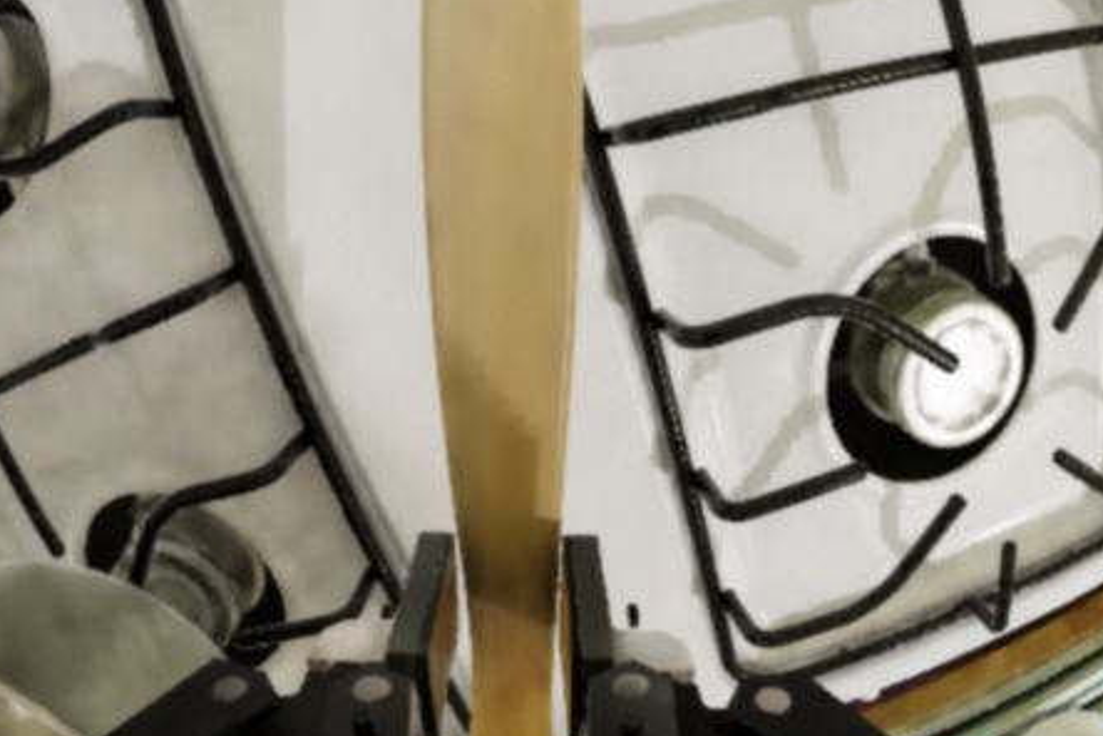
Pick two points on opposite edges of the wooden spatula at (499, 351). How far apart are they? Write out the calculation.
True size ≈ 2.3 cm
Opposite edges: (434, 351), (573, 351)
Size in pixels = 573 − 434 = 139 px
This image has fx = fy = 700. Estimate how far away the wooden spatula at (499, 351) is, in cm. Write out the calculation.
Depth = focal length × true size / size in pixels = 700 × 2.3 / 139 = 11.6 cm
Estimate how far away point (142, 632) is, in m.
0.169
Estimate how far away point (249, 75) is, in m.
0.186
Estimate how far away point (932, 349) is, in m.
0.185
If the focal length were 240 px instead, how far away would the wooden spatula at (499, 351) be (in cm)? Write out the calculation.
Depth = focal length × true size / size in pixels = 240 × 2.3 / 139 = 4.0 cm
